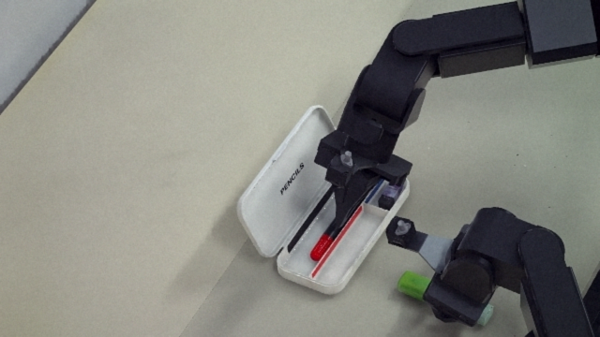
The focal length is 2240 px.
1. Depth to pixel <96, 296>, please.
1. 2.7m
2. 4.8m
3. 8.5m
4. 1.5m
1
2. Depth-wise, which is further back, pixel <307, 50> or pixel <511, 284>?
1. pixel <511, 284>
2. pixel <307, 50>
2
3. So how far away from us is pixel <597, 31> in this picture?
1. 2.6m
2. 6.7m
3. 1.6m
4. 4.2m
1
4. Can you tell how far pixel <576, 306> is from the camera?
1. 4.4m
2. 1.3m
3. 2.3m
3
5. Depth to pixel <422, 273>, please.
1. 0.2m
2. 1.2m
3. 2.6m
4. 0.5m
3
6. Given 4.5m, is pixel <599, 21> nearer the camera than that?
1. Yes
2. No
1
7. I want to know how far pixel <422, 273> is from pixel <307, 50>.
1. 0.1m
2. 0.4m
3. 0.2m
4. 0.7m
2
